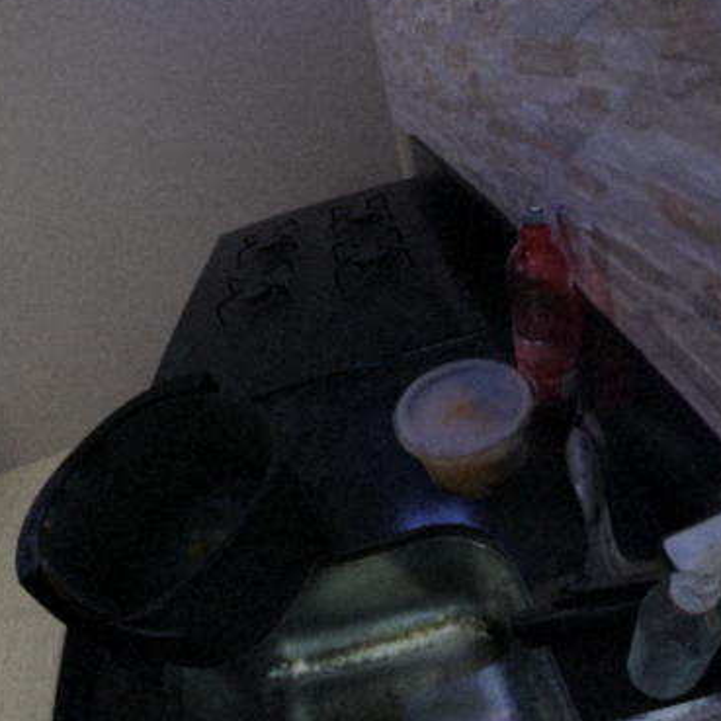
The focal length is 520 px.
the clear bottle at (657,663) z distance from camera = 21.4 cm.
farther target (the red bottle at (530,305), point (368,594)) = Point (368,594).
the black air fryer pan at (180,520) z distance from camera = 49.9 cm.
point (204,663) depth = 34.9 cm.
